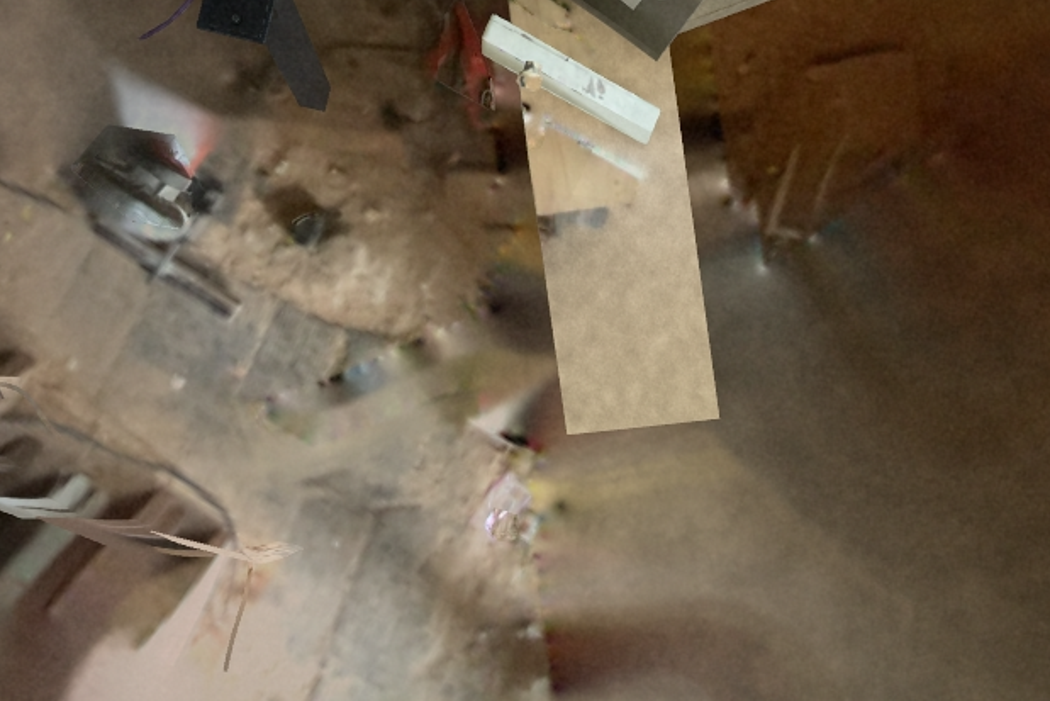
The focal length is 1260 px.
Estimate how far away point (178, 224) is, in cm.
247.7
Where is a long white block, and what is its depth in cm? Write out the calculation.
Position in the image: (513, 56)
Endpoints: (485, 32), (654, 128)
Span in the image = sqrt((654 - 485)**2 + (128 - 32)**2) = 194 px
Actual span ~ 27.4 cm
Distance from the camera = focal length * actual span / span in the image = 1260 * 27.4 / 194 = 178.0 cm
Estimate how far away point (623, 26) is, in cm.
182.7
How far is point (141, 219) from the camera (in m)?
2.45
